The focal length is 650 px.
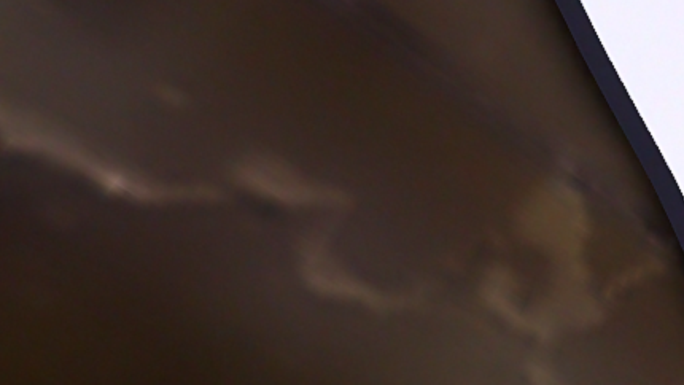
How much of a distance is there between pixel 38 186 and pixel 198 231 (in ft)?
0.132

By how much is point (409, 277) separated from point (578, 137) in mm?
78

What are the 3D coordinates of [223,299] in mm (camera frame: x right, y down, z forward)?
(-32, 29, 180)

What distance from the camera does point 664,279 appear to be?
215 mm

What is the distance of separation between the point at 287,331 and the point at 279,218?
0.032 metres

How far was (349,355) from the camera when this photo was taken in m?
0.185

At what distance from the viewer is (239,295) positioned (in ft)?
0.593

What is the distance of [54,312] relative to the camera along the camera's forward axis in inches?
6.68

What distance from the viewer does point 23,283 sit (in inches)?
6.66

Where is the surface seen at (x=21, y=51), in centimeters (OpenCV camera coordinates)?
(-8.2, -3.6, 17.9)

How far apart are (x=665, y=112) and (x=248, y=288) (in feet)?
0.485

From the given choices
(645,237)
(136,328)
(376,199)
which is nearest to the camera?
(136,328)

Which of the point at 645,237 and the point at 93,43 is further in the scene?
the point at 645,237

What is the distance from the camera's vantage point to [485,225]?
0.202m

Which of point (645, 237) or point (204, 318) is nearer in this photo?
point (204, 318)

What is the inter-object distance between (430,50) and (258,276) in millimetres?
89

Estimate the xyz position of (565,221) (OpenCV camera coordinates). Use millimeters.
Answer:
(73, 10, 209)

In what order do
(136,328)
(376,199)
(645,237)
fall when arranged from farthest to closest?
(645,237) → (376,199) → (136,328)

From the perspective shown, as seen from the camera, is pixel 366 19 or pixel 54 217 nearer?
pixel 54 217

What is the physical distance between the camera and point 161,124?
184 mm

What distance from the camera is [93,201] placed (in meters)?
0.176

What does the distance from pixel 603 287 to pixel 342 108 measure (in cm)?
10.3

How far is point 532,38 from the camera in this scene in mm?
218
